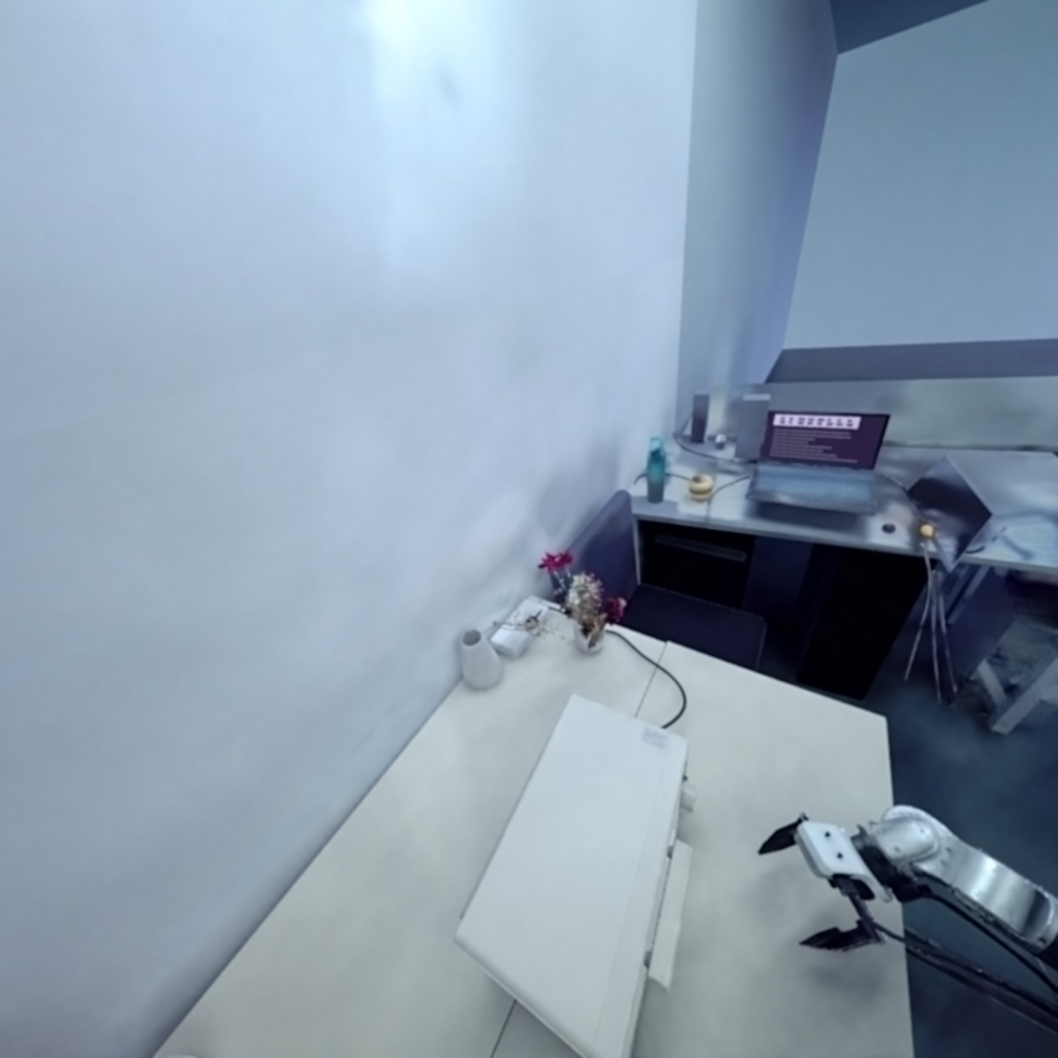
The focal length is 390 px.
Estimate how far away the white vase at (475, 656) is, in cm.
88.2
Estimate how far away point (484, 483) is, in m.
0.83
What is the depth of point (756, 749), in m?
0.68
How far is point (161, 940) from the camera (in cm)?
49.8
